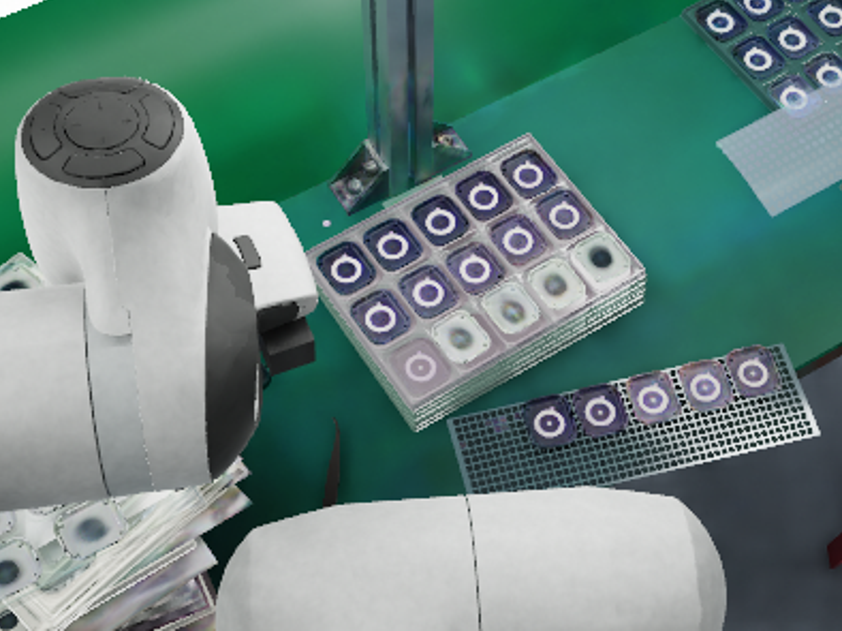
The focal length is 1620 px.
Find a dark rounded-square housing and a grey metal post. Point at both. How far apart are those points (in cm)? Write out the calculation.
Dark rounded-square housing: pixel (554, 413), depth ≈ 125.1 cm
Grey metal post: pixel (377, 163), depth ≈ 132.8 cm
Gap across the image ≈ 24.5 cm
Depth gap = 132.8 - 125.1 = 7.7 cm
Distance = √(gap across the image² + depth gap²) = √(24.5² + 7.7²) = 25.7 cm
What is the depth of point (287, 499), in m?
1.210
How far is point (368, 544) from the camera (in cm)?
78.2
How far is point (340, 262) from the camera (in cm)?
127.0
